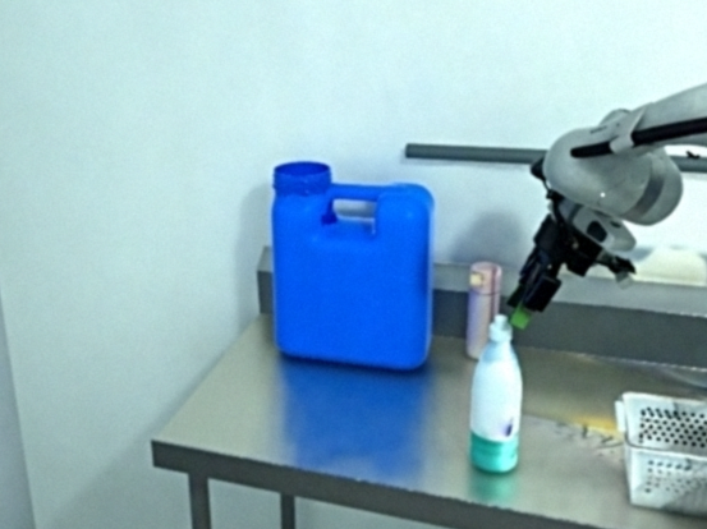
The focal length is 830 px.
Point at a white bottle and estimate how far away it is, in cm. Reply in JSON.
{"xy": [499, 408], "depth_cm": 133.4}
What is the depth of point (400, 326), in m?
1.663
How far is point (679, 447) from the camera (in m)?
1.370
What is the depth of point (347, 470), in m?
1.404
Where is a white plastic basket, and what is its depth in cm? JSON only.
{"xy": [673, 454], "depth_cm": 122.2}
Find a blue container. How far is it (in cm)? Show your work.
Pixel: (359, 268)
Endpoints: (348, 362), (354, 184)
Size in pixels = √((354 - 348)² + (362 - 184)²) = 178 px
True size ≈ 37.1 cm
Distance = focal length · true size / size in pixels = 830 · 37.1 / 178 = 173.0 cm
